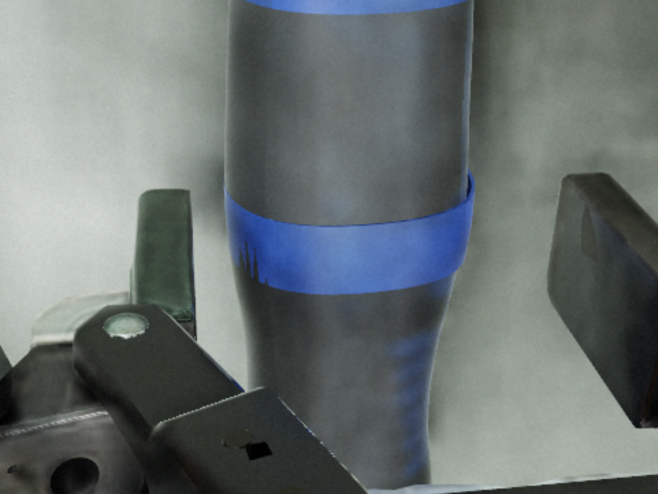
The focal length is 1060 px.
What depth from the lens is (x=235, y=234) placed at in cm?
15.4

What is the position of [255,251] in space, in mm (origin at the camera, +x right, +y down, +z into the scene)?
(-10, 1, 151)

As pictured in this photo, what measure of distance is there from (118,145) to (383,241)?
51mm

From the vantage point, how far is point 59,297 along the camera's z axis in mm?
182

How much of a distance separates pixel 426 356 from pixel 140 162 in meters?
0.056

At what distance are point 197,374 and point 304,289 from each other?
1.77 inches

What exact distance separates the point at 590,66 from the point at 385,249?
0.179ft

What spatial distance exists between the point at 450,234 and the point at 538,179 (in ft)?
0.128

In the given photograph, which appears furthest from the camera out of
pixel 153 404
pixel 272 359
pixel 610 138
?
pixel 610 138

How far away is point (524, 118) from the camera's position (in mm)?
179

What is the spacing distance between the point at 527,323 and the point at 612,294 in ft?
0.172

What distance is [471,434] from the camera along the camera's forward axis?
8.15 inches

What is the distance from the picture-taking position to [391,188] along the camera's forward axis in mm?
144

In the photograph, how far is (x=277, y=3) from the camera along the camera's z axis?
135 mm

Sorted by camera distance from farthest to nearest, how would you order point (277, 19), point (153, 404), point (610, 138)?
point (610, 138) > point (277, 19) > point (153, 404)

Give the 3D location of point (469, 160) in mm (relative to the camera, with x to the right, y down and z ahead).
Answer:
(24, -15, 181)

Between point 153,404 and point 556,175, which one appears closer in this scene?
point 153,404

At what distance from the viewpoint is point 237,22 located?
0.466ft

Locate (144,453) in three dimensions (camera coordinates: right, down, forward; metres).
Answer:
(-0.017, 0.019, 0.098)

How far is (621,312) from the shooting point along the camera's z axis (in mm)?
143

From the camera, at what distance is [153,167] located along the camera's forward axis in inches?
6.84

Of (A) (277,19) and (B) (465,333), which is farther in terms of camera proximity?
(B) (465,333)

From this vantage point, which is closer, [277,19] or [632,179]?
[277,19]
